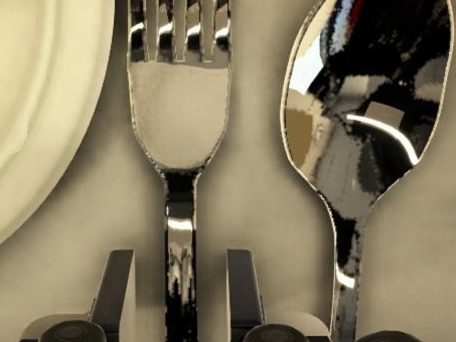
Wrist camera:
Up/down to aim the fingers at the spot at pixel (150, 329) (camera frame): Down
lateral gap from the jaws to the spot at pixel (0, 338): 4.8 cm to the left
the spot at pixel (150, 329) sideways distance from gripper: 0.8 cm to the left
